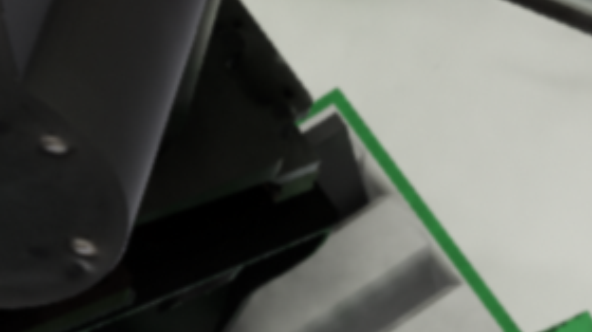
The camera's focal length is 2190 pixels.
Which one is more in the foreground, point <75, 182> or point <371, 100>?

Point <75, 182>.

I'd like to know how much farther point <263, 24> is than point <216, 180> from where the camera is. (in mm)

254 millimetres.

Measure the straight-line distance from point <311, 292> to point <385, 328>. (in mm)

20 millimetres.

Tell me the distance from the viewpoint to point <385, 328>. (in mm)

535 millimetres.

